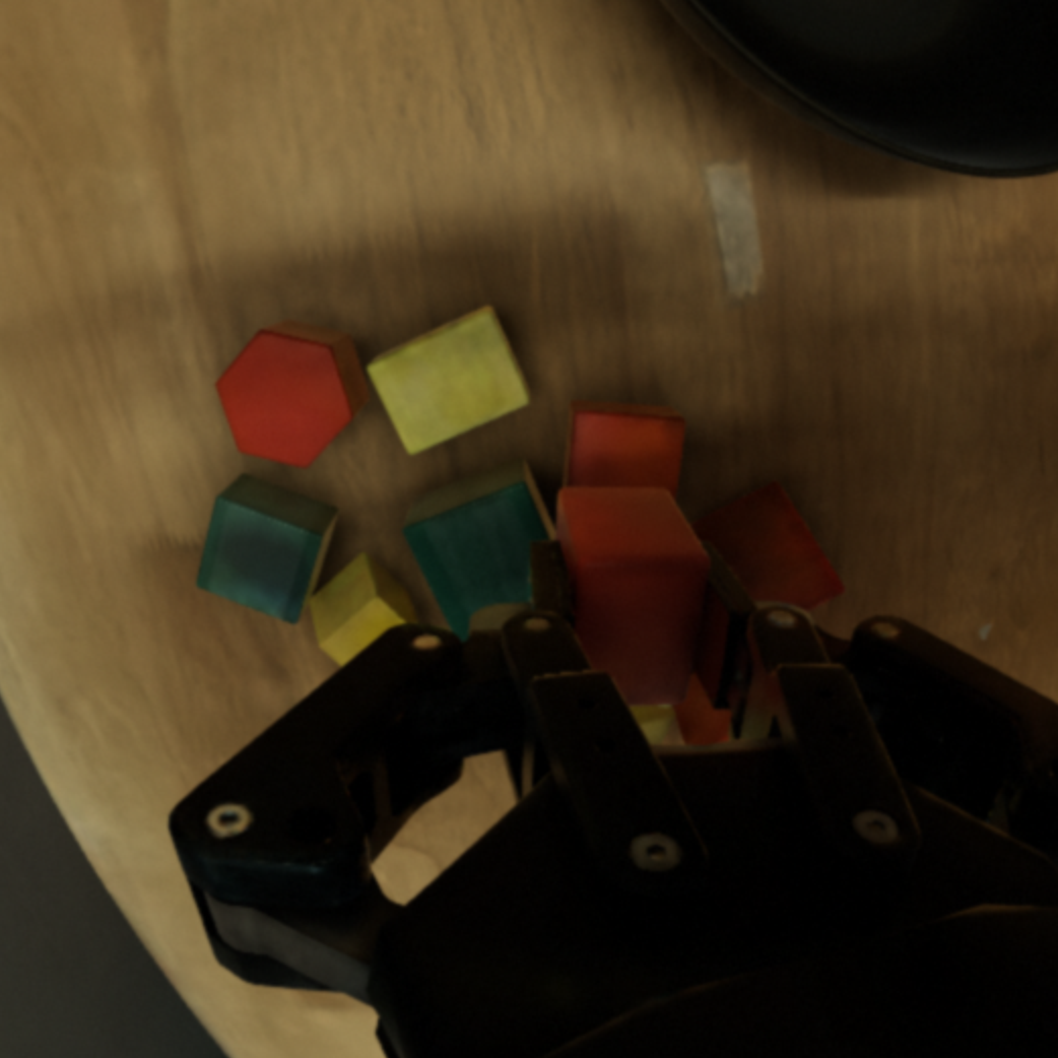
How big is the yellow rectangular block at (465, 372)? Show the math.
Physical size ≈ 3.8 cm
Edges: (386, 409), (511, 352)
Size in pixels = √((511 − 386)² + (409 − 352)²) = 137 px
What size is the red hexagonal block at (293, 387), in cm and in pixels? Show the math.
Physical size ≈ 4.4 cm
Edges: (237, 449), (344, 333)
Size in pixels = √((344 − 237)² + (449 − 333)²) = 158 px
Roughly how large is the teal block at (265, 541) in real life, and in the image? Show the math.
Physical size ≈ 3.9 cm
Edges: (242, 605), (286, 487)
Size in pixels = √((286 − 242)² + (605 − 487)²) = 126 px
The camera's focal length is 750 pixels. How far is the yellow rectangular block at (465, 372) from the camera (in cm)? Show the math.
Depth = focal length × physical size ÷ size in pixels = 750 × 3.8 ÷ 137 = 20.8 cm
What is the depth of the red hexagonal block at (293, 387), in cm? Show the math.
Depth = focal length × physical size ÷ size in pixels = 750 × 4.4 ÷ 158 = 20.9 cm
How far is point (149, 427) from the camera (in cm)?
22.6
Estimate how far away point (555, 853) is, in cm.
7.7
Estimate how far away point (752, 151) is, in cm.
19.9
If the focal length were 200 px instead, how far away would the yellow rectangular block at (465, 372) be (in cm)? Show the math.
Depth = focal length × physical size ÷ size in pixels = 200 × 3.8 ÷ 137 = 5.5 cm
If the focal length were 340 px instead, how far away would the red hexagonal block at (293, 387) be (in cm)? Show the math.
Depth = focal length × physical size ÷ size in pixels = 340 × 4.4 ÷ 158 = 9.5 cm
